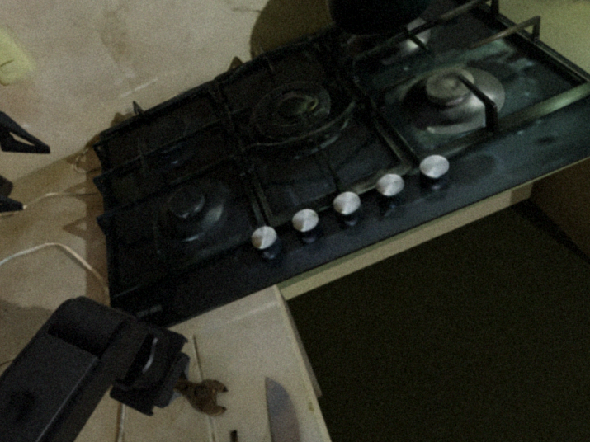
Depth of the surface at (376, 10) from the viewer?
around 732 mm
What's the camera depth reading for the surface at (11, 431)?
around 323 mm
Is the surface at (128, 352) nearer the camera than the gas stove grate @ (490, 123) is? (Y/N)
Y
So how far away from us is the knife @ (288, 434) in this picture?
around 549 mm
Roughly how far is the knife @ (288, 434) from the adjustable wrench @ (203, 403) in the actual scene?
around 125 mm
Quick one: depth of the adjustable wrench @ (203, 403)?
around 586 mm
Tell me the distance from the viewpoint to the surface at (411, 213).
around 630 mm
